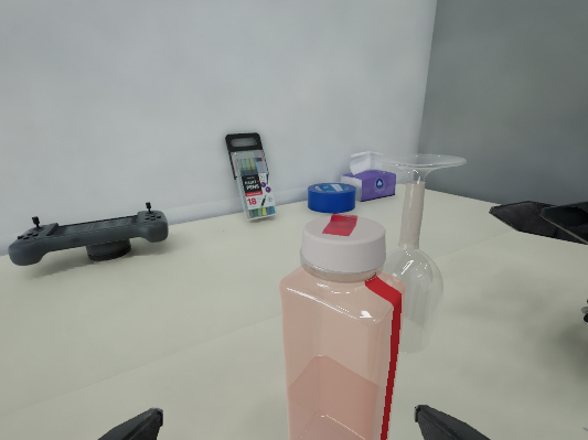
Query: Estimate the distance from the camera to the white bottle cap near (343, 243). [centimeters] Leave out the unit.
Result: 12.2
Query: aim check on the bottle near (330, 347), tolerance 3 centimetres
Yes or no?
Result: Yes.
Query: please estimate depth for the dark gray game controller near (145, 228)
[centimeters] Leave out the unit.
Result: 47.3
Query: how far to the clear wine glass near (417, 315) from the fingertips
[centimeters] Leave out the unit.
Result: 19.5
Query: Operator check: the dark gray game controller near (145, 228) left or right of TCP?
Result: left
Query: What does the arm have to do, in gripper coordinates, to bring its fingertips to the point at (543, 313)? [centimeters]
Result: 28.2 to the right / 6.9 down / 22.1 forward
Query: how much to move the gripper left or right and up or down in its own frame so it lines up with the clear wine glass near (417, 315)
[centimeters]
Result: 11.2 to the right / 4.0 down
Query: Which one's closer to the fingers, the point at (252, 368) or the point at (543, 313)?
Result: point at (252, 368)
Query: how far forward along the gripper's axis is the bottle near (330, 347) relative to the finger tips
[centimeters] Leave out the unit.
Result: 4.1
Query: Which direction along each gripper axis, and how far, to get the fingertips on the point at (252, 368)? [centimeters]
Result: 3.3 to the left / 9.3 down / 15.9 forward
